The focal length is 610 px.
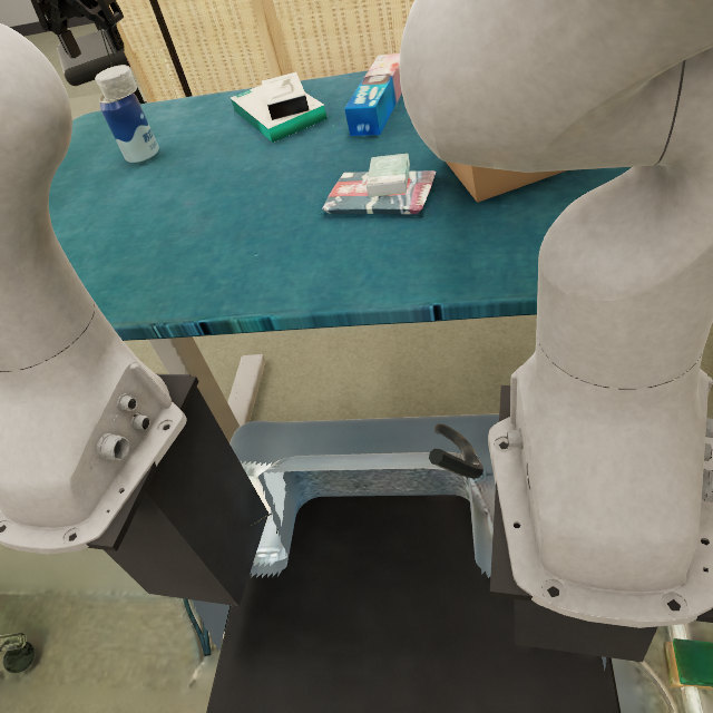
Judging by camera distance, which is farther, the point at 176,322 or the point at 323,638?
the point at 323,638

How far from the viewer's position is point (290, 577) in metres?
1.097

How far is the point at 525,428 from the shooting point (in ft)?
1.544

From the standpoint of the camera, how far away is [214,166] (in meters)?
1.038

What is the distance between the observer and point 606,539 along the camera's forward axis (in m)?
0.411

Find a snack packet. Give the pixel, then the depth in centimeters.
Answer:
[355, 201], 85.5 centimeters

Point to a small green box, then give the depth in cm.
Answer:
(393,166), 86.2 cm

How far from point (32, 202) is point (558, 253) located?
1.231 feet

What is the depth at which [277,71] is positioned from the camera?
6.077ft

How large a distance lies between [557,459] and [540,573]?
0.093 m

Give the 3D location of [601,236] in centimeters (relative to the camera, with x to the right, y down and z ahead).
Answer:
(14.2, -7.0, 35.5)

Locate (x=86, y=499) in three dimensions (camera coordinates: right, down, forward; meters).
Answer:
(-0.248, 0.131, 0.562)

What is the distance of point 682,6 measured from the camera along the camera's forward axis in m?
0.179

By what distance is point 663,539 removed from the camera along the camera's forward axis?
1.323ft

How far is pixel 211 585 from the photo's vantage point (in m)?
0.786

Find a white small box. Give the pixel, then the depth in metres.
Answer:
[290, 96], 1.043 metres

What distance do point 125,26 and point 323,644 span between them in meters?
1.806

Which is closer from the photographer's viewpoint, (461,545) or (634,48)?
(634,48)

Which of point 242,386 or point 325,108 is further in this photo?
point 242,386

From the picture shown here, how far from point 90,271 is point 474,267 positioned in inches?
21.49
